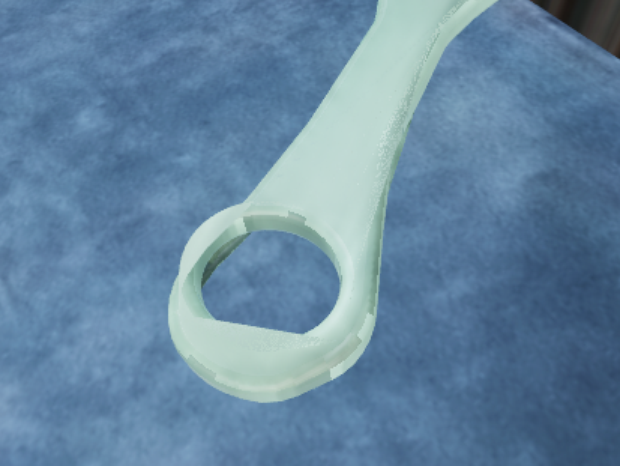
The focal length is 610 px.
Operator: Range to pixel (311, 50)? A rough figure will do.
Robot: About 24 cm.
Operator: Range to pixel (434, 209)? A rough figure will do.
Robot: About 20 cm.
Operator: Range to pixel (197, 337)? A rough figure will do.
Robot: About 8 cm.
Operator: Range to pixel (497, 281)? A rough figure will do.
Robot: About 19 cm.
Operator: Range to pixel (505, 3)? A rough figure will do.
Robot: About 24 cm.
